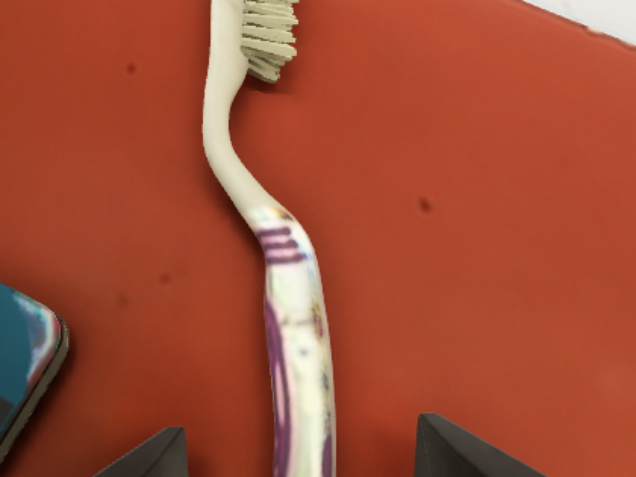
Point column 352, row 127 and point column 299, row 252 differ in depth, and the closer of them is point column 299, row 252.
The picture puts point column 514, row 93 at a depth of 12.6 centimeters.
The vector from point column 299, row 252 to point column 382, row 279 has a length of 2.0 centimeters.
Along the camera's viewing axis, point column 408, row 165 is 12.0 centimeters out.
